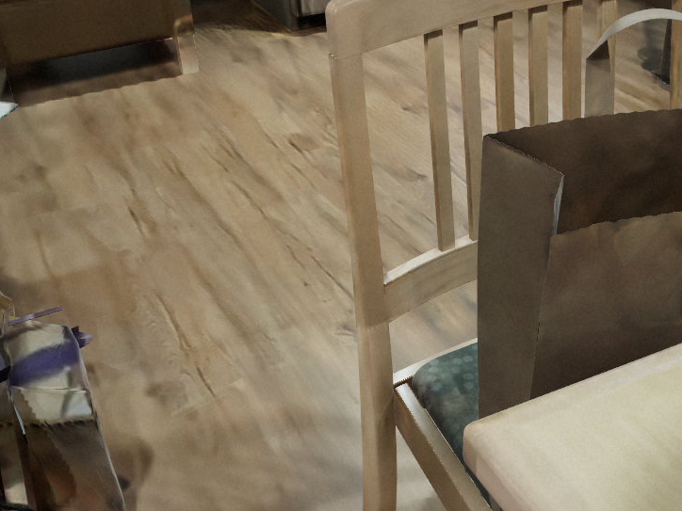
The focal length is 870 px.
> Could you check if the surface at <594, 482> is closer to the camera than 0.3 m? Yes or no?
No.
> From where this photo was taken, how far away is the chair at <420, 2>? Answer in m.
0.90
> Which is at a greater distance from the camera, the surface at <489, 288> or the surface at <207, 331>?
surface at <207, 331>
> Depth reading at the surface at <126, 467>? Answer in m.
1.53
